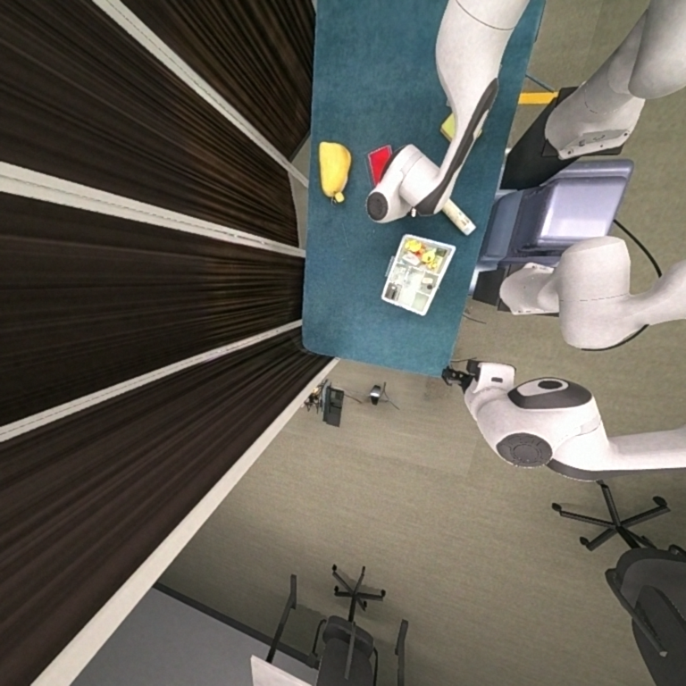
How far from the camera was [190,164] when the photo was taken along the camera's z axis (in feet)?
2.465

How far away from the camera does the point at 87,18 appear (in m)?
0.534

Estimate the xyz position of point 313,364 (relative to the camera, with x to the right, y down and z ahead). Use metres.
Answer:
(-0.140, 0.102, 1.047)

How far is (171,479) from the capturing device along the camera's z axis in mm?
442

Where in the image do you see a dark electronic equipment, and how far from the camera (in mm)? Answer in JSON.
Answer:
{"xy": [332, 415], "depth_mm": 2081}

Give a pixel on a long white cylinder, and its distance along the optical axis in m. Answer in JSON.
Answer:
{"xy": [454, 216], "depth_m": 0.801}

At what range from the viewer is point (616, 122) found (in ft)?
1.990

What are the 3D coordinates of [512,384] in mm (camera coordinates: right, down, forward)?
(354, 87, 468)

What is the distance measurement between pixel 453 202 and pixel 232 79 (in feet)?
3.154

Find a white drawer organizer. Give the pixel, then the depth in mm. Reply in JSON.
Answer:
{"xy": [408, 299], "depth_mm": 772}

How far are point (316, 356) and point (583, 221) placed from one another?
3.631ft

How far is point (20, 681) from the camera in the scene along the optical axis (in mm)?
224

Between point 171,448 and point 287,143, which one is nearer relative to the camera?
point 171,448

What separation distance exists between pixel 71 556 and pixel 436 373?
1.067 meters

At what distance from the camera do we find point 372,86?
2.595 ft

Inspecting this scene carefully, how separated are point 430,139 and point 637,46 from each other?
1.493ft

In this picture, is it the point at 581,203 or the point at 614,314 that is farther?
the point at 581,203

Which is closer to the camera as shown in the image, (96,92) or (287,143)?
(96,92)

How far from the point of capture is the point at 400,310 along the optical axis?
3.178 ft

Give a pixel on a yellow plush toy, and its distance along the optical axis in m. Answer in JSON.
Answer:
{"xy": [335, 171], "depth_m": 0.821}

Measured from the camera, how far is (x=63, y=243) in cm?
49.2
